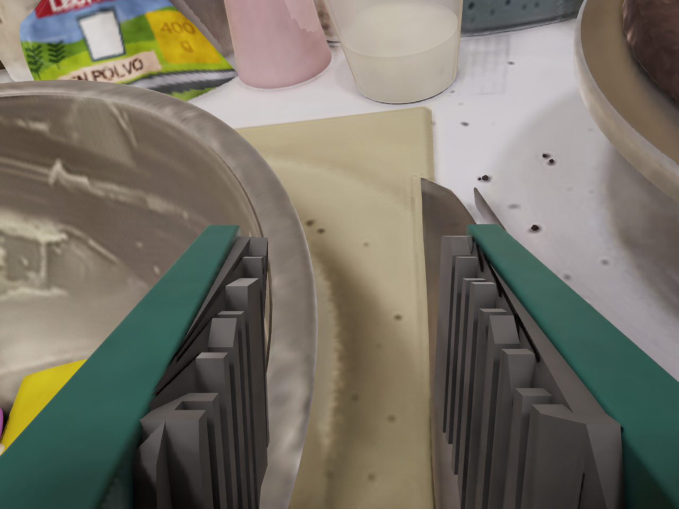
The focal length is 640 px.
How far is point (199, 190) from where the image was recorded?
0.820ft

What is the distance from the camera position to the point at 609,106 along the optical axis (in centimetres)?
21.3

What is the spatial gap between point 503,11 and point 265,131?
211 mm

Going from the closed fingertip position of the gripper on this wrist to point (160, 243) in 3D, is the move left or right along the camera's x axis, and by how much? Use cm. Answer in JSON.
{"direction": "left", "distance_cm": 8.2}

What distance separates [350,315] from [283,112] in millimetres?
216

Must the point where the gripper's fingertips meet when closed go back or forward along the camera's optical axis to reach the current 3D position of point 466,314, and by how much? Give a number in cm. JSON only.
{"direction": "back", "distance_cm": 1.8}

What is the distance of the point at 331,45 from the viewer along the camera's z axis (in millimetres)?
549

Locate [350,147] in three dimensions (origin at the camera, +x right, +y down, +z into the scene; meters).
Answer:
(0.008, -0.072, 0.432)

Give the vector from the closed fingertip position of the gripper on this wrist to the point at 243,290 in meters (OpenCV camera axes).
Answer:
(-0.010, -0.005, -0.024)

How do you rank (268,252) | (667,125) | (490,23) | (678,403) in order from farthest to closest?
1. (490,23)
2. (667,125)
3. (268,252)
4. (678,403)

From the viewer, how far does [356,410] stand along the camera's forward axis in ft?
0.933

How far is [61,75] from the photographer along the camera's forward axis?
49.1 cm

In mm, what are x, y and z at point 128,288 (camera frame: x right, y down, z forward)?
(-103, 17, 311)

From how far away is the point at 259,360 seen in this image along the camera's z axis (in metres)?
0.066

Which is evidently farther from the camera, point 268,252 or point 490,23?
point 490,23

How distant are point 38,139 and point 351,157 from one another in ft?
0.641

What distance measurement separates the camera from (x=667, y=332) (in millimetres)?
286

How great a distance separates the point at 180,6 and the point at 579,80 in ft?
1.280

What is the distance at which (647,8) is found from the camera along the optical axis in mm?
232

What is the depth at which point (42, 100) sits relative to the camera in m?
0.281

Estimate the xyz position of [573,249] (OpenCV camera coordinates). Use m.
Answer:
(0.122, -0.002, 0.332)

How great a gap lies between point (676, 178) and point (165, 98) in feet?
0.598

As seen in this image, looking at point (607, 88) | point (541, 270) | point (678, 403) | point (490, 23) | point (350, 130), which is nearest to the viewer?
point (678, 403)

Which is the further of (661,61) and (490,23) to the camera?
(490,23)

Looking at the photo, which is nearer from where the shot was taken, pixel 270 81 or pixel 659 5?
pixel 659 5

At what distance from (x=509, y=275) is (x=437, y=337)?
22 mm

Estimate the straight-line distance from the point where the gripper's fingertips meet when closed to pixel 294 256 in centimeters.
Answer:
8.9
